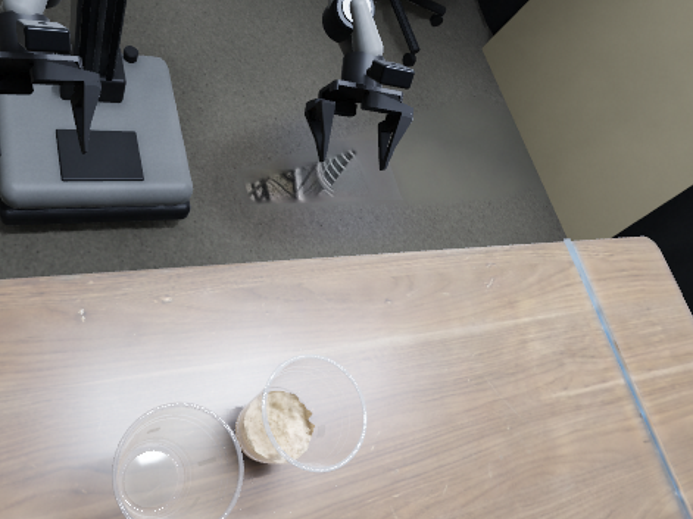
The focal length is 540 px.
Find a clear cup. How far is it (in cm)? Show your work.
Location: (334, 446)
Edges: (273, 463), (348, 371)
Apparent span = sqrt((348 - 273)^2 + (463 - 371)^2) = 119 px
True span ≈ 10.3 cm
Distance = focal length * true span / apparent span = 540 * 10.3 / 119 = 46.7 cm
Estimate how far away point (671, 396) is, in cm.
78.5
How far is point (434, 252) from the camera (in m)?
0.72
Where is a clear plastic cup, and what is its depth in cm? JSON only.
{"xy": [208, 474], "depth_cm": 44.7}
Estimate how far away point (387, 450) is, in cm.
58.5
